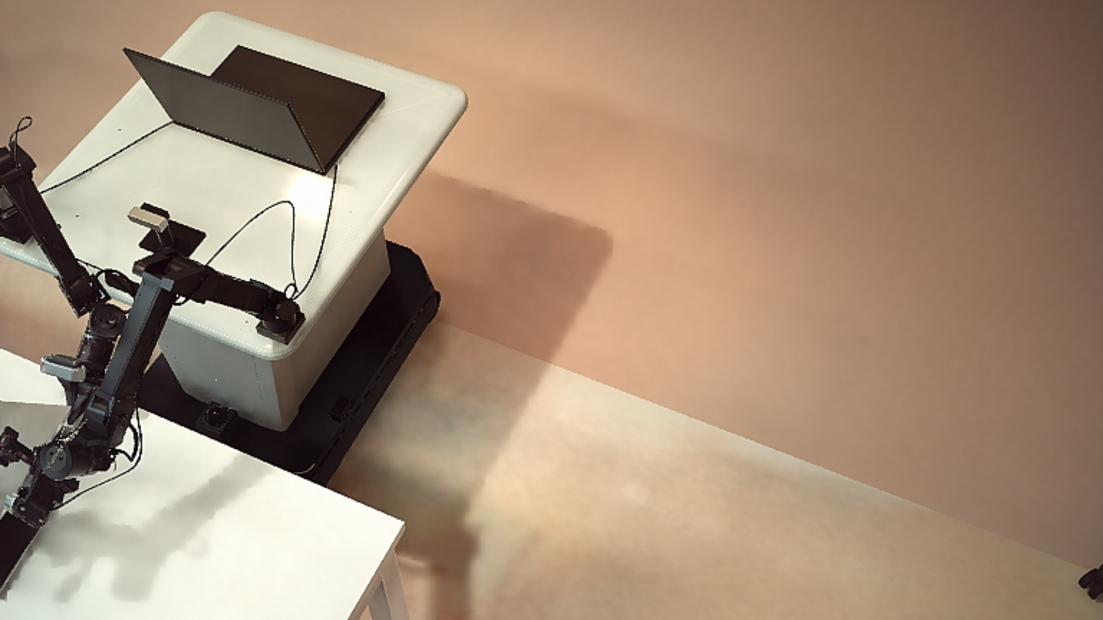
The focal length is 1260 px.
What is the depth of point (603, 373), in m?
3.214
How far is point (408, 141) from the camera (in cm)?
266.7
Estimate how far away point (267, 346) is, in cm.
235.3
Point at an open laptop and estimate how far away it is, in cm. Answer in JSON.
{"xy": [279, 108], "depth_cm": 239.0}
